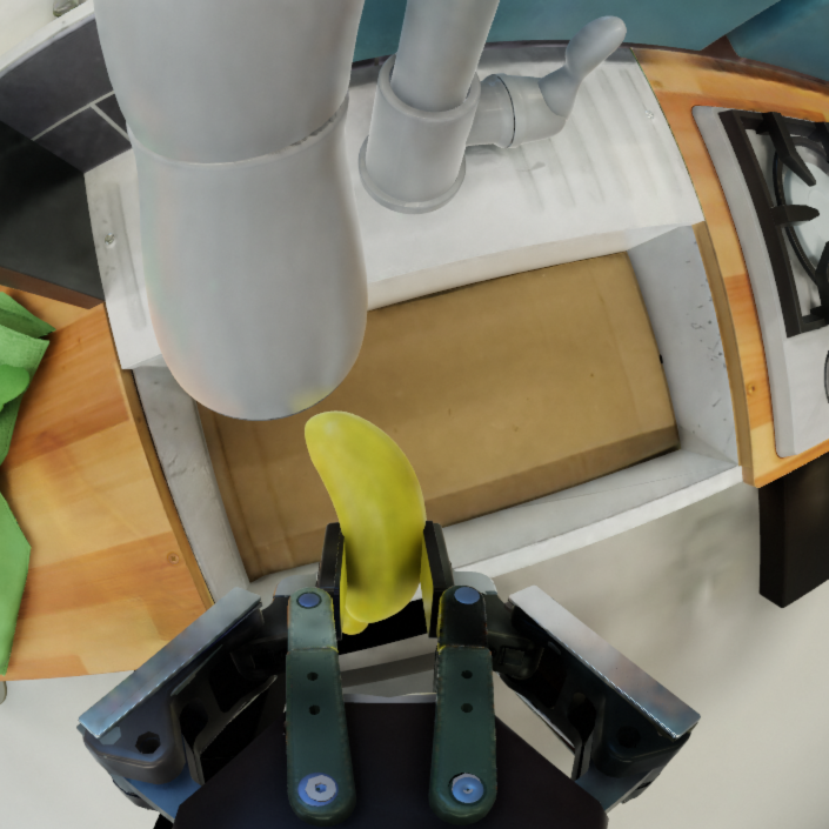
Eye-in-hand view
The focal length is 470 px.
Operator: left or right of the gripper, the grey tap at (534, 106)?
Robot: right
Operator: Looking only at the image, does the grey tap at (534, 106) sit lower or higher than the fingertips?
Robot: higher
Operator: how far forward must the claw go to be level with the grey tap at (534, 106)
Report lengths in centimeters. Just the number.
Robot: 3.7
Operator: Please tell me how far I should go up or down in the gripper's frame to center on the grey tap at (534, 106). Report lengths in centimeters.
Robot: 16.2 up
